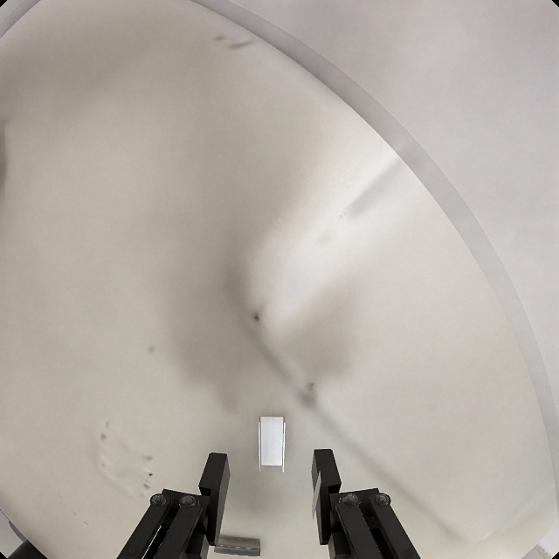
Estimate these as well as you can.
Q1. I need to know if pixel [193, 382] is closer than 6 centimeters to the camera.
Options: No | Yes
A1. No

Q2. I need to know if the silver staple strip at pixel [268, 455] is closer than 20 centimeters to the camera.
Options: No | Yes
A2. Yes

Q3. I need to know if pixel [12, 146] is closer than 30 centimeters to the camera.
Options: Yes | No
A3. Yes

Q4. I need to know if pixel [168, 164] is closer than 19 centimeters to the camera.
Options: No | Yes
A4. Yes

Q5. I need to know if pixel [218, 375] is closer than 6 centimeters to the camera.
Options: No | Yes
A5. No

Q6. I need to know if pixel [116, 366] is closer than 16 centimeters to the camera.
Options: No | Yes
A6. Yes

